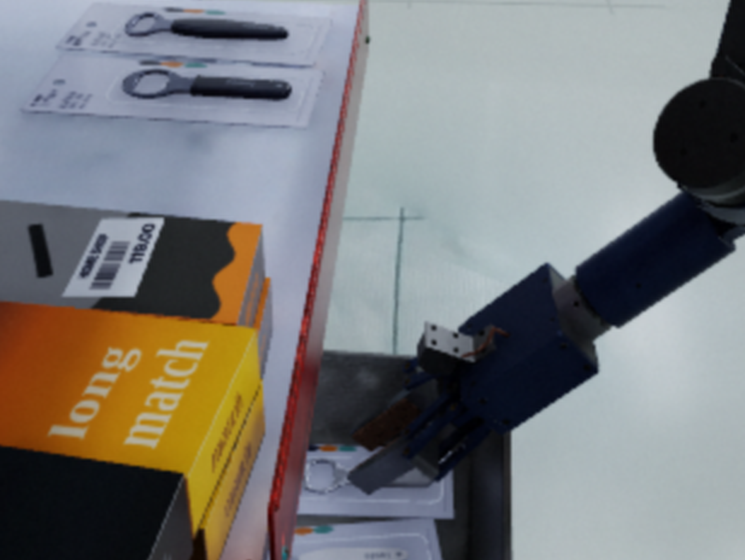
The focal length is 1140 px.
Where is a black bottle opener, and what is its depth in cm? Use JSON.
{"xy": [116, 97], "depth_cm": 64.6}
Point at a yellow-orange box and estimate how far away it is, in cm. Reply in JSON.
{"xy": [232, 479], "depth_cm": 38.5}
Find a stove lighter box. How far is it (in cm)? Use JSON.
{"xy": [18, 259], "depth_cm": 43.0}
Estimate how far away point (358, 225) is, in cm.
223.2
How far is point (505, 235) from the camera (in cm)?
220.7
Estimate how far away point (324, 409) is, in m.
0.866
